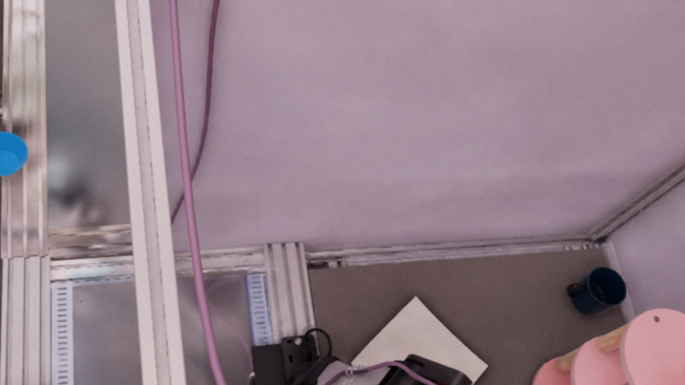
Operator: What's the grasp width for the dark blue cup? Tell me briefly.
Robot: 0.12 m or so.
